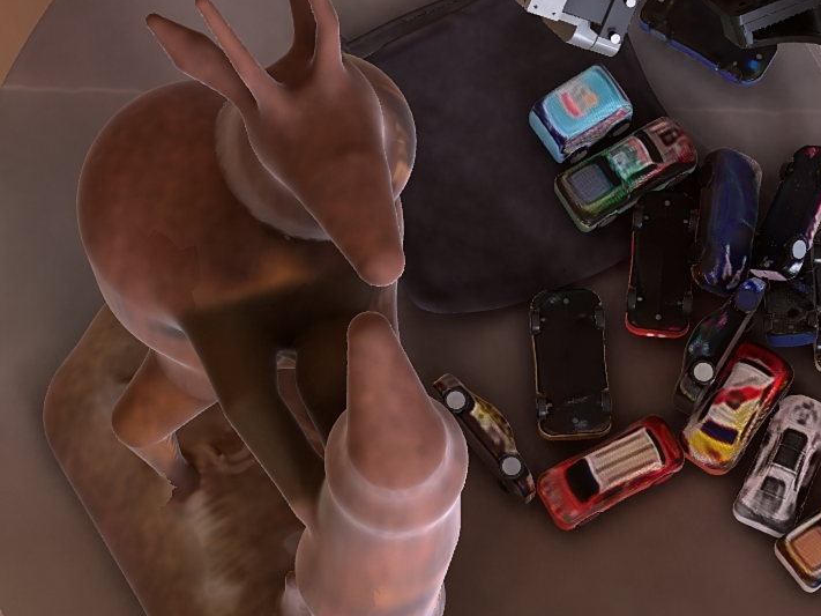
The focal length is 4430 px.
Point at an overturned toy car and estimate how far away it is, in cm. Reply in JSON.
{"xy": [659, 222], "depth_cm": 204.8}
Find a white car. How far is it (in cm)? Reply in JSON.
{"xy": [785, 473], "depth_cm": 201.8}
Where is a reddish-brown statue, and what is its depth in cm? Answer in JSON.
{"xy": [207, 186], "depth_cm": 170.6}
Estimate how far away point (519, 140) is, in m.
2.070
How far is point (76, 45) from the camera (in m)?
2.079
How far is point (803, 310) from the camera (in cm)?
203.8
